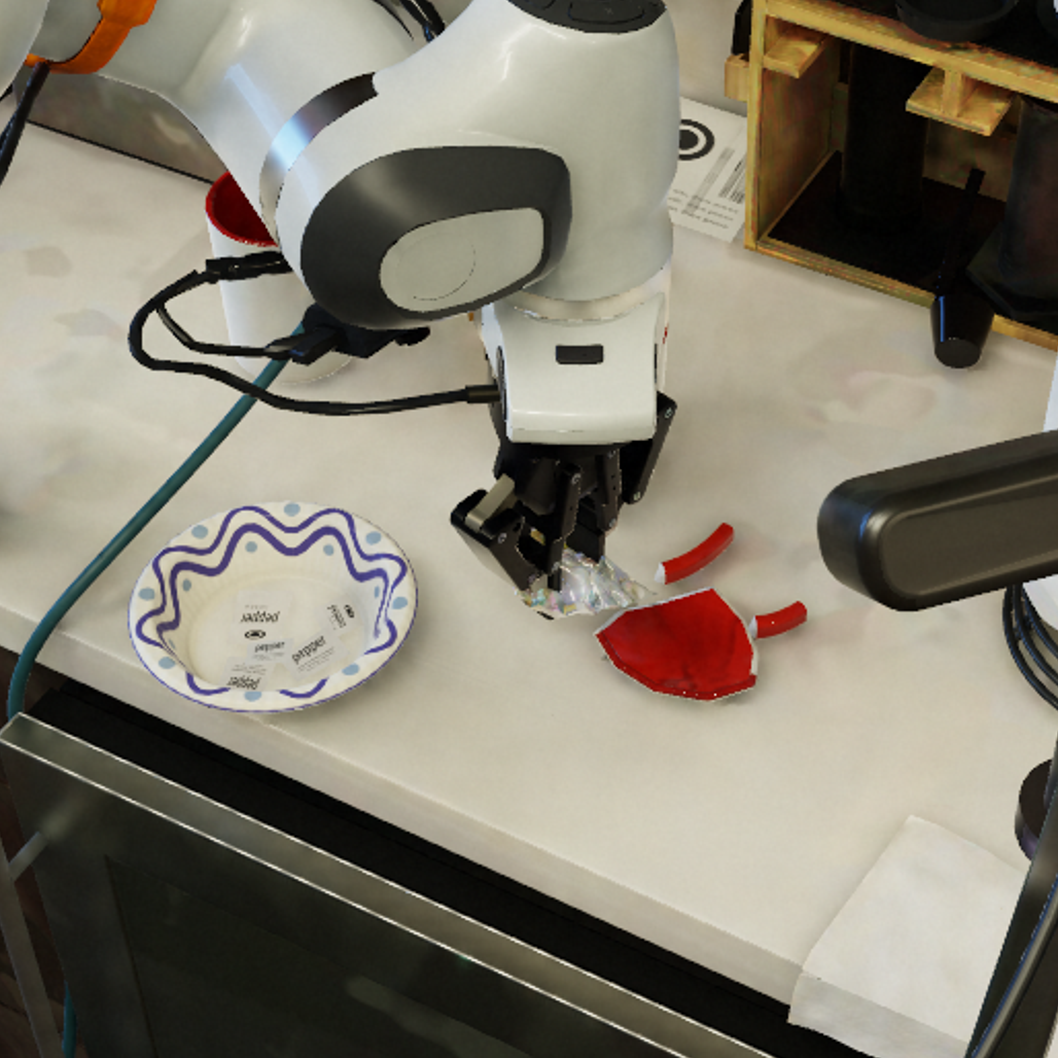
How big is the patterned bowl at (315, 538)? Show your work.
Physical size ≈ 14.9 cm
Edges: (131, 640), (413, 575)
Apparent size = √((413 − 131)² + (640 − 575)²) = 289 px
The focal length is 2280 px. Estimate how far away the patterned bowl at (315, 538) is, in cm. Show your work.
Distance from the camera = focal length × physical size / apparent size = 2280 × 14.9 / 289 = 117.6 cm
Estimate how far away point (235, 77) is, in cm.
93.2
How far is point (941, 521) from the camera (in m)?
0.54
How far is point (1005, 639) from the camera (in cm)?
124.0
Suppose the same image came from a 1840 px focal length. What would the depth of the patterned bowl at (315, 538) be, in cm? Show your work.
Distance from the camera = focal length × physical size / apparent size = 1840 × 14.9 / 289 = 94.9 cm
